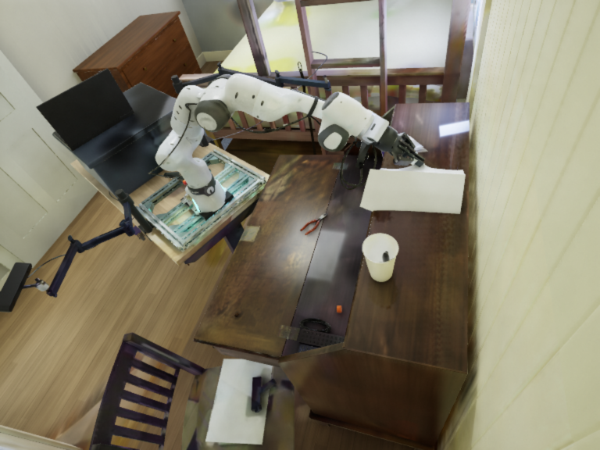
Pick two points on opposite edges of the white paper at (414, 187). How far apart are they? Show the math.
Actual size ≈ 27.7 cm
Edges: (364, 186), (463, 189)
Apparent size = √((463 − 364)² + (189 − 186)²) = 99 px
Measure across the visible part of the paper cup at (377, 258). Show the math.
Actual size ≈ 12.2 cm
Edges: (372, 278), (384, 233)
Apparent size = √((384 − 372)² + (278 − 233)²) = 47 px
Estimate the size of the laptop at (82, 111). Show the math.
Actual size ≈ 35.8 cm
Edges: (54, 129), (120, 89)
Apparent size = √((120 − 54)² + (129 − 89)²) = 77 px
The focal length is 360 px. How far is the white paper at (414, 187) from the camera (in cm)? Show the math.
Depth = focal length × actual size / apparent size = 360 × 27.7 / 99 = 100.7 cm
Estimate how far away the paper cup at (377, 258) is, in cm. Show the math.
Depth = focal length × actual size / apparent size = 360 × 12.2 / 47 = 93.4 cm
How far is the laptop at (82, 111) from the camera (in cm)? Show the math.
Depth = focal length × actual size / apparent size = 360 × 35.8 / 77 = 167.4 cm
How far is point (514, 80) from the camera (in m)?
0.703
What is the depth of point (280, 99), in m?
1.103
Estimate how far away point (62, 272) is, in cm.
128.1
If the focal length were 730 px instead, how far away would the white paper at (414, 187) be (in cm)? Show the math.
Depth = focal length × actual size / apparent size = 730 × 27.7 / 99 = 204.3 cm
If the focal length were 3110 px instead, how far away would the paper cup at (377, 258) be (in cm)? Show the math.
Depth = focal length × actual size / apparent size = 3110 × 12.2 / 47 = 807.3 cm
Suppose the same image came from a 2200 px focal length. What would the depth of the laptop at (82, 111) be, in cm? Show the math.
Depth = focal length × actual size / apparent size = 2200 × 35.8 / 77 = 1022.9 cm
